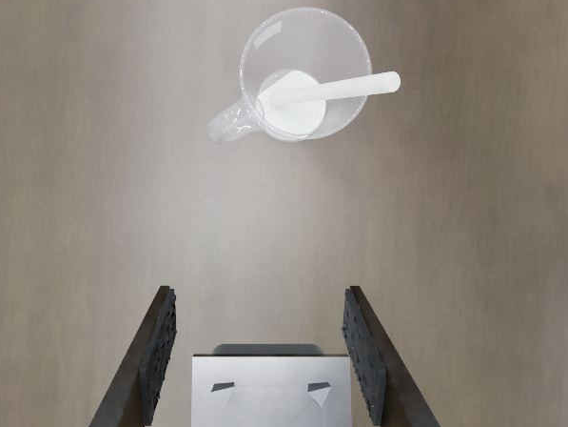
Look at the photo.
Image-frame vertical shift to point the jaws at the white straw at x=293, y=97: Up.
nearest to tool tip (the spot at x=40, y=368 vs the spot at x=88, y=249): The spot at x=88, y=249.
jaw alignment to the spot at x=508, y=354: Right 21.8 cm, down 13.9 cm.
the white straw at x=293, y=97 horizontal side vs hand: Right.
the white straw at x=293, y=97 distance from viewpoint: 32.7 cm.
